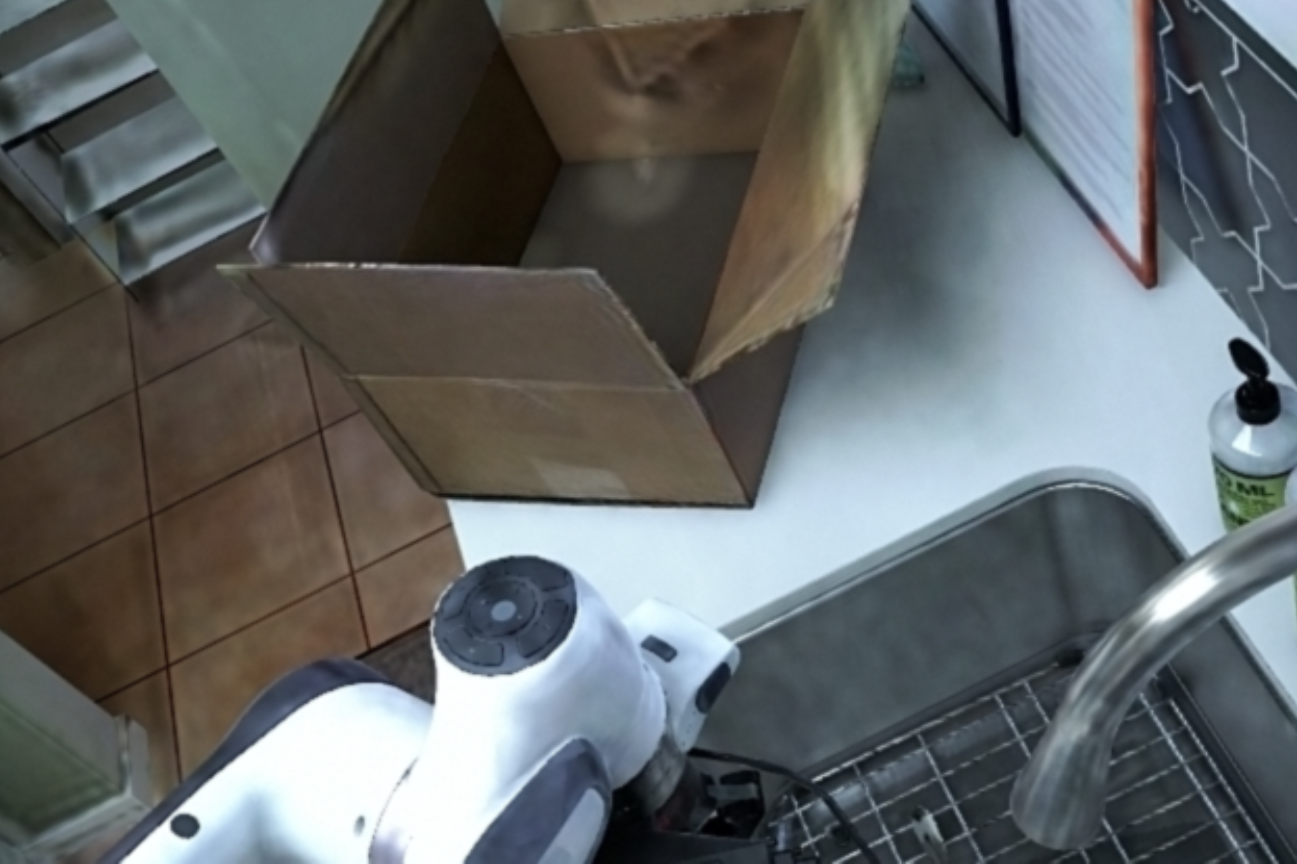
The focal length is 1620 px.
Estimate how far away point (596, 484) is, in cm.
132.4
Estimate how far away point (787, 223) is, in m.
1.17
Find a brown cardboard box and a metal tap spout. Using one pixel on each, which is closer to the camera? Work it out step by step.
Brown cardboard box: pixel (669, 246), depth ≈ 150.3 cm
Metal tap spout: pixel (1168, 615), depth ≈ 70.9 cm
Comparison: 70.9 < 150.3
Closer to the camera: metal tap spout
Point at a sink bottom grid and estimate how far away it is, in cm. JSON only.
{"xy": [1075, 654], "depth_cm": 136.9}
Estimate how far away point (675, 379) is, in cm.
115.9
